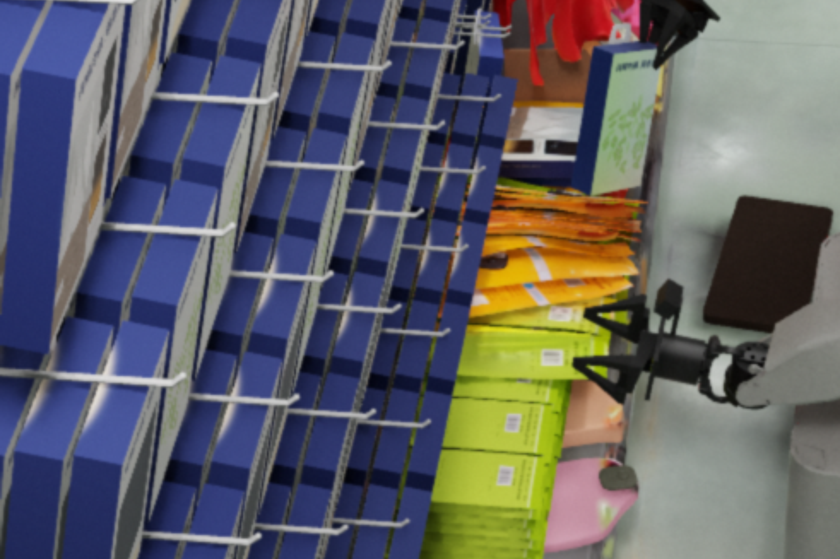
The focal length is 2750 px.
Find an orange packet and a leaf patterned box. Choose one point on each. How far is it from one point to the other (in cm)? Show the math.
Orange packet: pixel (623, 247), depth ≈ 371.0 cm
Leaf patterned box: pixel (620, 154), depth ≈ 360.3 cm
Offset in the image plane ≈ 12.7 cm
Depth offset = 371.0 - 360.3 = 10.7 cm
Straight-line distance = √(offset in the image plane² + depth offset²) = √(12.7² + 10.7²) = 16.6 cm
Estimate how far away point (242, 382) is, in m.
2.116
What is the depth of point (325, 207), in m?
2.303
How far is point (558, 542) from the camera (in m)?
3.434
